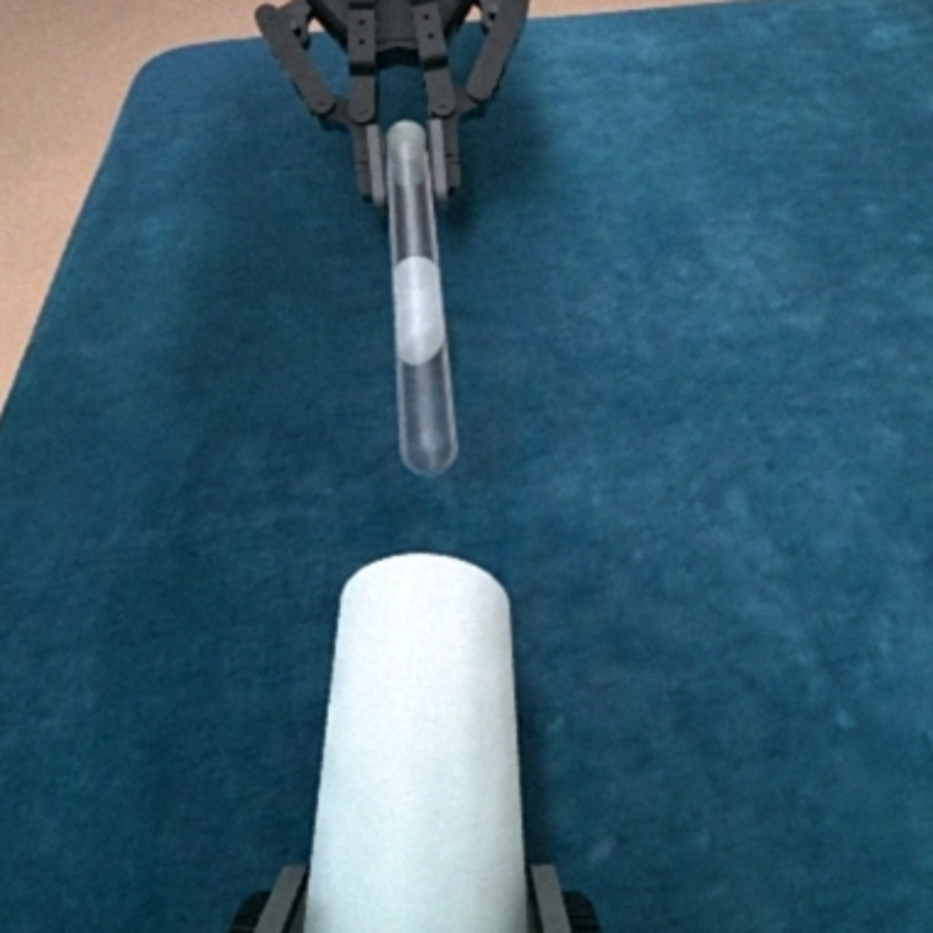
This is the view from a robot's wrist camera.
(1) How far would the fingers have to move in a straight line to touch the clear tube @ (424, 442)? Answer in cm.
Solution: around 14.9 centimeters
